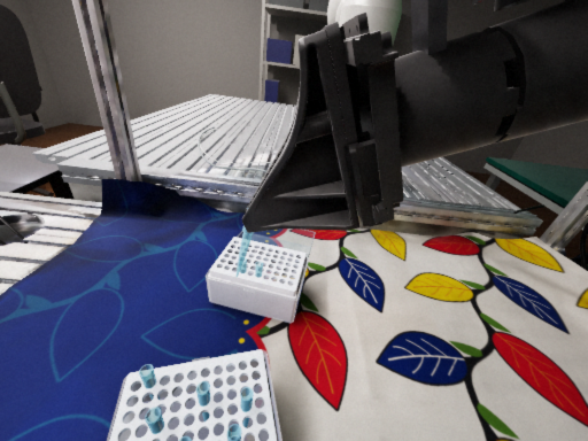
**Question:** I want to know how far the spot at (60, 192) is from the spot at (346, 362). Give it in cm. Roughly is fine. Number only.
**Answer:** 95

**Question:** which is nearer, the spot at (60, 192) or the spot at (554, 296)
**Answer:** spot at (554, 296)

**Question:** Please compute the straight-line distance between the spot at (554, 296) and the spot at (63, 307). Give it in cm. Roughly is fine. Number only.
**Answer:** 74

